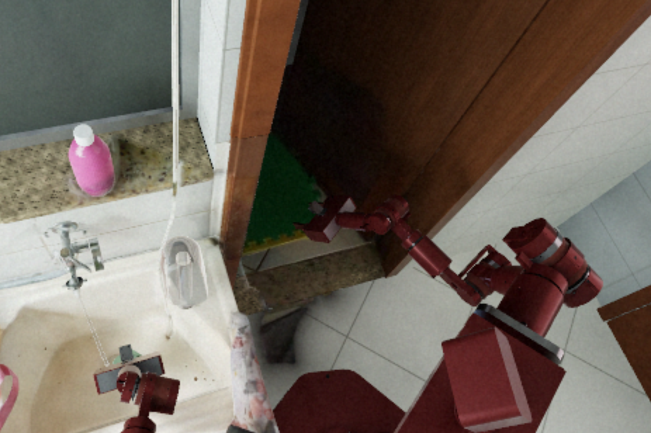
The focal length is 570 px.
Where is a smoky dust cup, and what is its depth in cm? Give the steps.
Pixel: (186, 277)
Edge pixels: (161, 276), (205, 269)
Apparent size = √((205 − 161)² + (276 − 269)²) = 45 px
Physical size ≈ 9.9 cm
Distance = focal length × physical size / apparent size = 570 × 9.9 / 45 = 125.4 cm
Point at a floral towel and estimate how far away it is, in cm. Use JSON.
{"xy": [243, 392], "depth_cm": 124.6}
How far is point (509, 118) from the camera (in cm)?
143.9
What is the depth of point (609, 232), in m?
2.34
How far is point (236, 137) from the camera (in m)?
1.02
